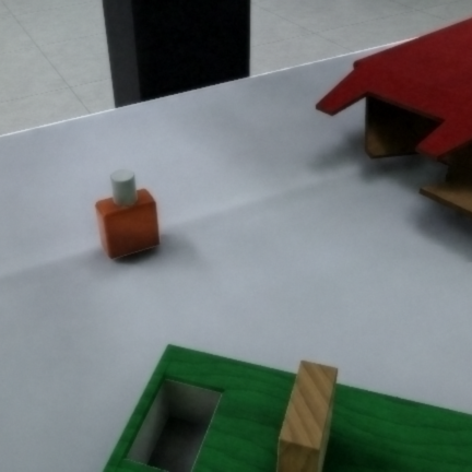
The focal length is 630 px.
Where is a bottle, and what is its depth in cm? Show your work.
Pixel: (139, 211)
Edges: (120, 169), (133, 252)
Apparent size = √((133 - 120)² + (252 - 169)²) = 84 px
Physical size ≈ 3.6 cm
Depth = focal length · physical size / apparent size = 630 · 3.6 / 84 = 27.0 cm
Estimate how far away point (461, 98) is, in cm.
28.9
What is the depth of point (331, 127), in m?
0.35
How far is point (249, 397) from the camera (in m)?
0.16
